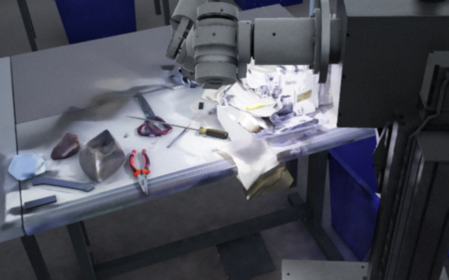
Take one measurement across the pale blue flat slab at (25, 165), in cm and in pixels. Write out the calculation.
Real span ≈ 11.1 cm
Edge pixels: (8, 169), (45, 162)
Span in pixels = √((45 − 8)² + (169 − 162)²) = 38 px
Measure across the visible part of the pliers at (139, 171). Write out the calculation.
Real span ≈ 5.2 cm
Edge pixels: (132, 171), (149, 171)
Span in pixels = 149 − 132 = 17 px
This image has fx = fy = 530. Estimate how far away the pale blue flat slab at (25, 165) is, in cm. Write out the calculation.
Distance from the camera = focal length × real span / span in pixels = 530 × 11.1 / 38 = 154.8 cm
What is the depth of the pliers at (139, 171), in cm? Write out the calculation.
Distance from the camera = focal length × real span / span in pixels = 530 × 5.2 / 17 = 162.1 cm
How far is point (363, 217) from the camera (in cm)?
206.3
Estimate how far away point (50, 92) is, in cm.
201.8
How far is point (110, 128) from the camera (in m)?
1.806
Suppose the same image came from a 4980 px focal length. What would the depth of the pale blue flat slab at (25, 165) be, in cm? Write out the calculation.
Distance from the camera = focal length × real span / span in pixels = 4980 × 11.1 / 38 = 1454.7 cm
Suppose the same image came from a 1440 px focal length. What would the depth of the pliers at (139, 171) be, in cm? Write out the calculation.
Distance from the camera = focal length × real span / span in pixels = 1440 × 5.2 / 17 = 440.5 cm
